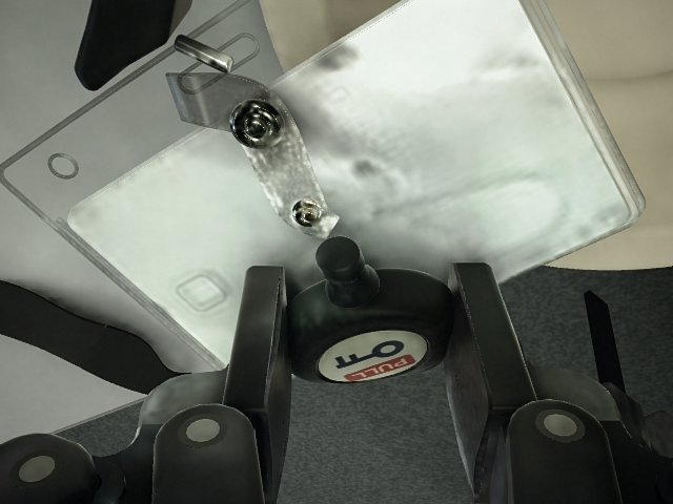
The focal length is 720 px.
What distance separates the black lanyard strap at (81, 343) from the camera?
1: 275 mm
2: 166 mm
1
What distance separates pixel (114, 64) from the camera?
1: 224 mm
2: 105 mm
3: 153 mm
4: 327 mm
2
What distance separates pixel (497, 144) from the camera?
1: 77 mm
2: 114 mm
2
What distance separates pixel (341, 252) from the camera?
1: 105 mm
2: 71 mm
1
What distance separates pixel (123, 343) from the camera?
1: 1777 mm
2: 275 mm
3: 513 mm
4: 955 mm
2
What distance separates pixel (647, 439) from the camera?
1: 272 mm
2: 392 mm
2
